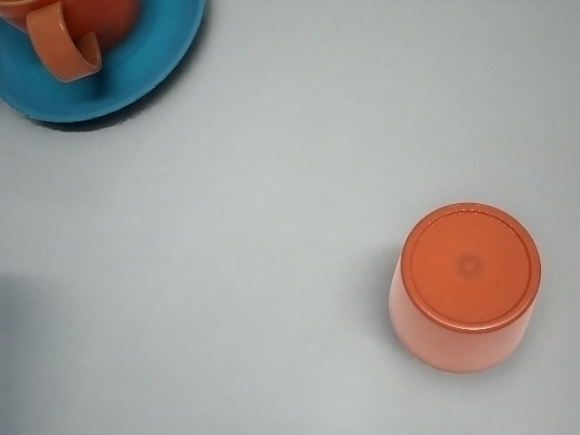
**Question:** Can you tell how far the spot at <118, 69> is from the camera?
a: 5.4 in b: 9.1 in
**Answer:** b

**Question:** What depth would a depth sensor at the camera report for the spot at <109, 372>?
a: 24.9 in b: 7.8 in c: 13.9 in
**Answer:** b

**Question:** What's the range from the camera to the spot at <509, 14>?
a: 17.3 in b: 8.1 in
**Answer:** b

**Question:** Estimate the distance between the camera and the spot at <304, 178>.
a: 4.8 in b: 8.0 in
**Answer:** b

**Question:** Is it more than 10 in from the camera to the spot at <118, 376>?
a: No b: Yes
**Answer:** a

**Question:** Depth of the spot at <96, 294> from the viewer?
a: 15.5 in b: 29.6 in c: 4.3 in d: 8.2 in
**Answer:** d

**Question:** What is the true 3D distance from the spot at <118, 69> to the spot at <118, 376>?
a: 13.7 in b: 23.5 in c: 8.0 in d: 4.7 in
**Answer:** d

**Question:** What's the z-distance of the spot at <242, 74> from the camera?
a: 14.0 in b: 8.8 in
**Answer:** b

